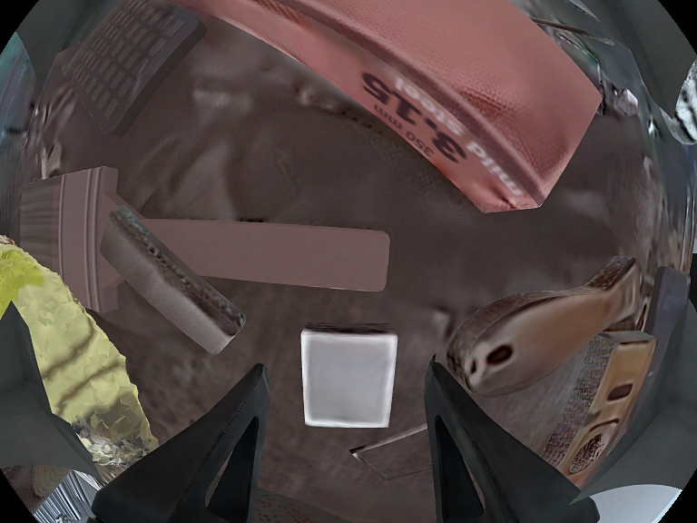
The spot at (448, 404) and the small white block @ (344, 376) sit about 41 mm from each other.
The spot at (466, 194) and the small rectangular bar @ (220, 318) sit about 105 mm from each other.
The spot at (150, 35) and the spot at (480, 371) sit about 224 mm from each other.
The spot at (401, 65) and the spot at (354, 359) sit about 96 mm from each other.
